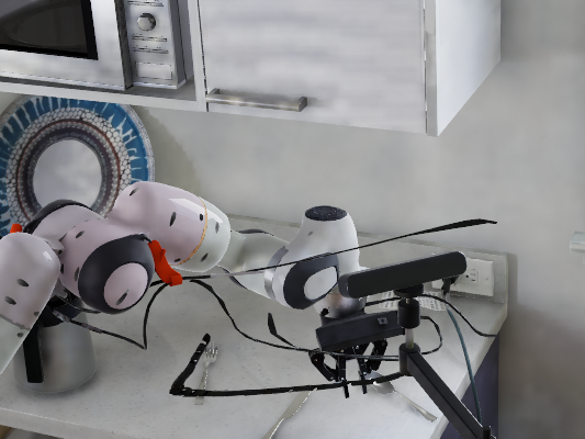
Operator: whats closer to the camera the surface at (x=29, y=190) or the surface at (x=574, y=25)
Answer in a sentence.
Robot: Of the surface at (x=29, y=190) and the surface at (x=574, y=25), nearest the camera position is the surface at (x=574, y=25).
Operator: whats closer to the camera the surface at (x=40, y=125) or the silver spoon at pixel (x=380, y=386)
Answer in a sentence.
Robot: Of the surface at (x=40, y=125) and the silver spoon at pixel (x=380, y=386), nearest the camera position is the silver spoon at pixel (x=380, y=386).
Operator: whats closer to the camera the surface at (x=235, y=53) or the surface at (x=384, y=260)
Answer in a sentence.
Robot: Of the surface at (x=235, y=53) and the surface at (x=384, y=260), nearest the camera position is the surface at (x=235, y=53).
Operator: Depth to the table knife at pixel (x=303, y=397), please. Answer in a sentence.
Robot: Seen from the camera, the table knife at pixel (x=303, y=397) lies at a depth of 2.46 m.
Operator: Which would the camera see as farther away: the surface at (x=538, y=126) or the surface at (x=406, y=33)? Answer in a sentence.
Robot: In this photo, of the surface at (x=538, y=126) and the surface at (x=406, y=33), the more distant one is the surface at (x=538, y=126).
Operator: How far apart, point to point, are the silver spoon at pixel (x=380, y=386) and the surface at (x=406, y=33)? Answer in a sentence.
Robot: The surface at (x=406, y=33) lies at a distance from the silver spoon at pixel (x=380, y=386) of about 0.67 m.
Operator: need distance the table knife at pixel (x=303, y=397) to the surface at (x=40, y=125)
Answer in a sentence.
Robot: Going straight from the table knife at pixel (x=303, y=397) to the surface at (x=40, y=125) covers 0.92 m.
